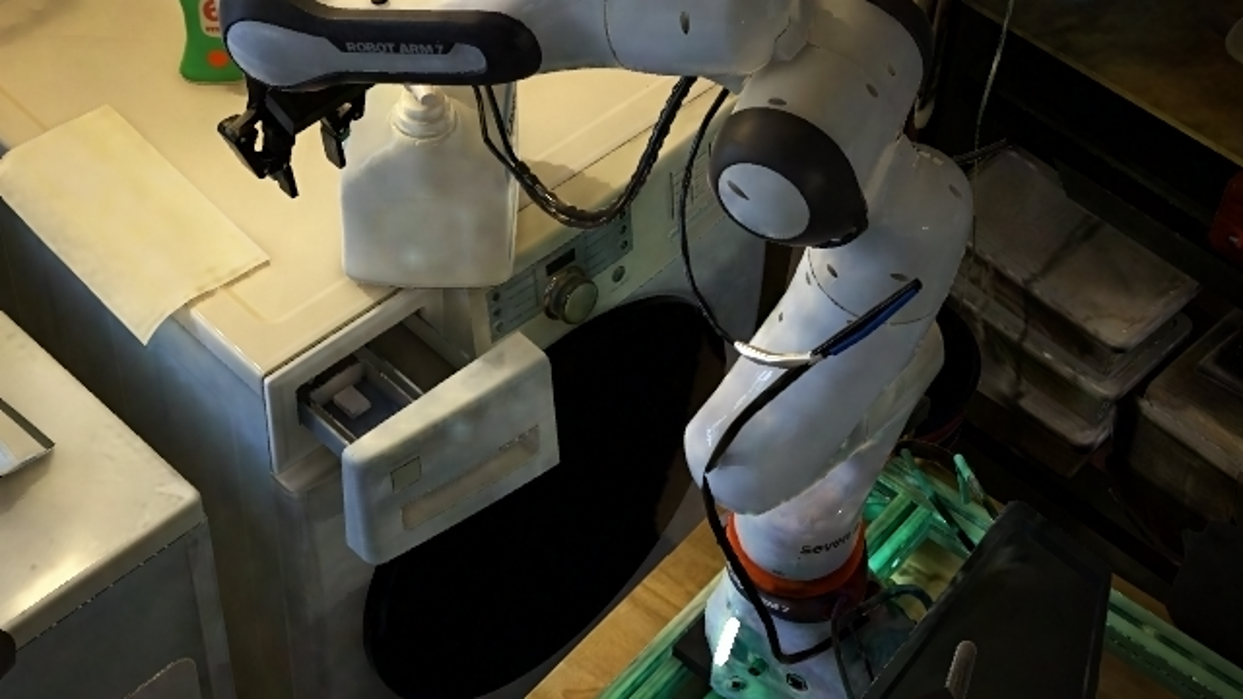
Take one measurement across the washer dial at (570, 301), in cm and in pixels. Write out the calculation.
Real size ~ 5.0 cm
Edges: (557, 315), (592, 280)
Size in the image = sqrt((592 - 557)**2 + (315 - 280)**2) = 49 px
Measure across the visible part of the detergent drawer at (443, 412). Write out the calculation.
Real size ~ 22.7 cm
Edges: (341, 471), (545, 354)
Size in the image = sqrt((545 - 341)**2 + (471 - 354)**2) = 235 px
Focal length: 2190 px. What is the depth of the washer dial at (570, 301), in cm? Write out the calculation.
Depth = focal length * real size / size in the image = 2190 * 5.0 / 49 = 223.5 cm
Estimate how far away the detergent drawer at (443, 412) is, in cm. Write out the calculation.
Depth = focal length * real size / size in the image = 2190 * 22.7 / 235 = 211.5 cm
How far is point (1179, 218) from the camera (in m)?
2.596
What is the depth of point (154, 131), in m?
2.266
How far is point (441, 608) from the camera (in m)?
2.400
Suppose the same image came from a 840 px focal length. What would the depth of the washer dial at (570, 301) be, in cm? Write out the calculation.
Depth = focal length * real size / size in the image = 840 * 5.0 / 49 = 85.7 cm
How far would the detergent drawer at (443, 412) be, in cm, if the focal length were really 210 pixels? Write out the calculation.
Depth = focal length * real size / size in the image = 210 * 22.7 / 235 = 20.3 cm
